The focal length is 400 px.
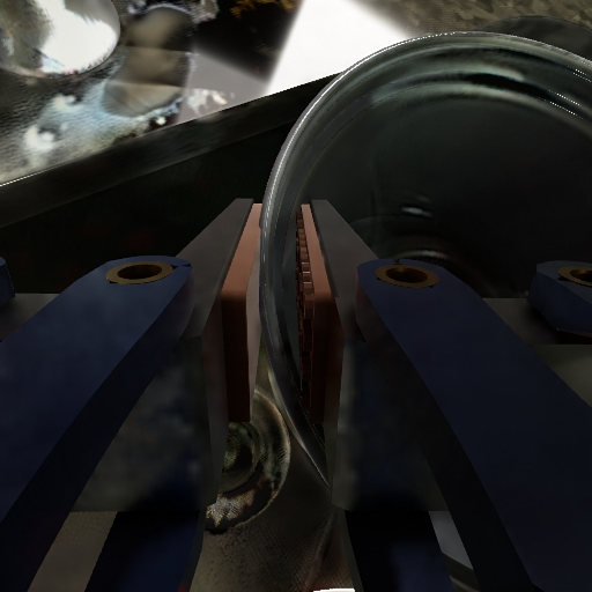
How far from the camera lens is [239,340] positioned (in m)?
0.050

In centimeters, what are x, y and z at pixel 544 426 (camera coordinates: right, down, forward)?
(1.2, 0.7, 2.0)

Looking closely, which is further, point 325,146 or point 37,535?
point 325,146

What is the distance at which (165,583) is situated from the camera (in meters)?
0.038

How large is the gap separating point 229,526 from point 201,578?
3.1cm

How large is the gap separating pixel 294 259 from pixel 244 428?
18.7 cm

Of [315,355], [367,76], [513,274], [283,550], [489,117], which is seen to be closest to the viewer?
[315,355]

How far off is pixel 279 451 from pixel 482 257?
0.602ft

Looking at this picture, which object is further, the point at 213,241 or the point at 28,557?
the point at 213,241

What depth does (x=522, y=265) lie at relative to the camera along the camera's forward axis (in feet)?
0.534

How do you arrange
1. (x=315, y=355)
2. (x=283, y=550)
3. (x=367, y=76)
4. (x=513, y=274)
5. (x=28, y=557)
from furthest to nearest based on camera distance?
(x=283, y=550) → (x=513, y=274) → (x=367, y=76) → (x=315, y=355) → (x=28, y=557)

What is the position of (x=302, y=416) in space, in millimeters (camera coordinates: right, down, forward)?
(1, 20, 65)

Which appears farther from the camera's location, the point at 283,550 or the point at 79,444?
the point at 283,550

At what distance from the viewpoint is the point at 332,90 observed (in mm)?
89

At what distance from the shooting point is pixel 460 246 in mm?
170

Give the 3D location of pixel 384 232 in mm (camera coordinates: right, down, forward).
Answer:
(37, -26, 165)

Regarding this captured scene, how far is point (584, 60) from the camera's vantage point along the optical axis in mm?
109

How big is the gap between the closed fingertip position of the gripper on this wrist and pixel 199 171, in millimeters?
87

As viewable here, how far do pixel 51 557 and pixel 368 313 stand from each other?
11.16 inches

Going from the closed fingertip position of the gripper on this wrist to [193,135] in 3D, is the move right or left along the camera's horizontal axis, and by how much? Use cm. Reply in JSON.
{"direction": "left", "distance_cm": 3.3}

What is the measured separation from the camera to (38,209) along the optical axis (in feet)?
0.437

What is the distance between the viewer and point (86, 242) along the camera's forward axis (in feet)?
0.539

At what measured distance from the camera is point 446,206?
16.3 cm

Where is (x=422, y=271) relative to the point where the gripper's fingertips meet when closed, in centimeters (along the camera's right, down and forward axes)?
(1.6, 1.0, -5.8)

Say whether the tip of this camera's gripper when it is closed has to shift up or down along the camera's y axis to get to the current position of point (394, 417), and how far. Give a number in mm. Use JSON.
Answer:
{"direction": "down", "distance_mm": 24}

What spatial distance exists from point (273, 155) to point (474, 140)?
89 millimetres

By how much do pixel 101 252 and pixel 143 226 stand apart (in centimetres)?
2.2
